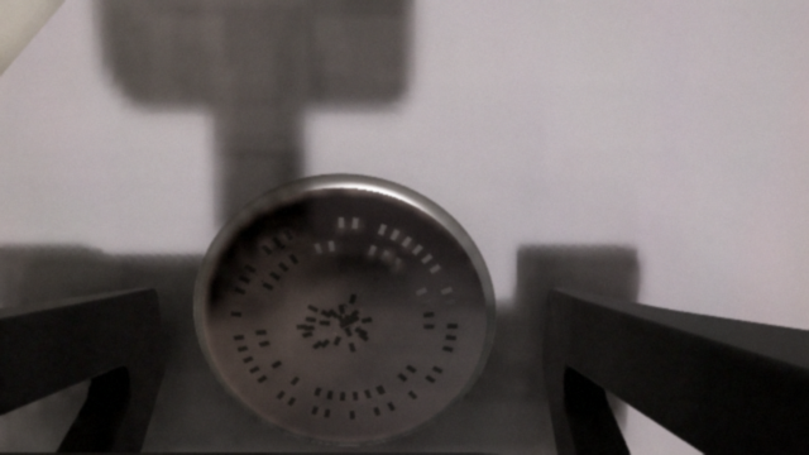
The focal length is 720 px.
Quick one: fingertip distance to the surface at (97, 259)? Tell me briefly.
4.5cm away.
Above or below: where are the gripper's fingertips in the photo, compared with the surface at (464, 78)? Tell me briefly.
In the photo, the gripper's fingertips are below the surface at (464, 78).
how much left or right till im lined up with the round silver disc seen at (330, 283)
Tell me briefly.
About 0.4cm to the left, I think.
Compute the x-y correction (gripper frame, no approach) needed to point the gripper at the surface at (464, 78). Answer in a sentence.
Shift 1.7cm to the right and 3.8cm up.
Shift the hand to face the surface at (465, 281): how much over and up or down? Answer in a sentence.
It needs 1.9cm to the right and 0.5cm up.
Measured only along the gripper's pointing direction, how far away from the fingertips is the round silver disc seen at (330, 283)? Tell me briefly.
Approximately 0.7cm.
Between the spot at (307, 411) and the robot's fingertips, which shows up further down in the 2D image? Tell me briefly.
In the 2D image, the spot at (307, 411) appears further down.
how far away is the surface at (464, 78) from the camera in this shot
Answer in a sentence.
It's about 11.1cm away.
